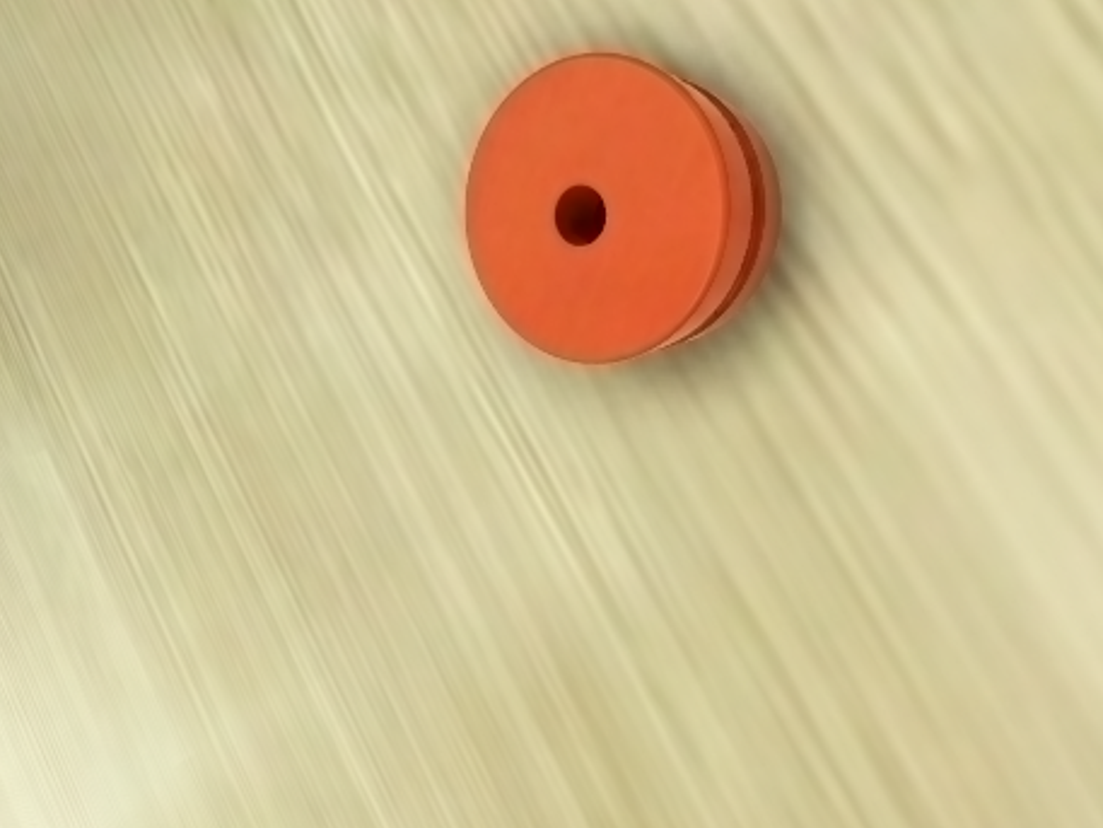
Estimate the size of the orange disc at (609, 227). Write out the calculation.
Actual size ≈ 3.5 cm
Endpoints: (609, 53), (609, 363)
Apparent size = 363 - 53 = 310 px
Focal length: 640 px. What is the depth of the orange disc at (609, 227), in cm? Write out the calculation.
Depth = focal length * actual size / apparent size = 640 * 3.5 / 310 = 7.2 cm
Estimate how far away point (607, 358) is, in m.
0.077
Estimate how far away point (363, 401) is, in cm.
13.1
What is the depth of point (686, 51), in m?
0.087
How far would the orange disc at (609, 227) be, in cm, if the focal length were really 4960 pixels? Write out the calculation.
Depth = focal length * actual size / apparent size = 4960 * 3.5 / 310 = 56.0 cm
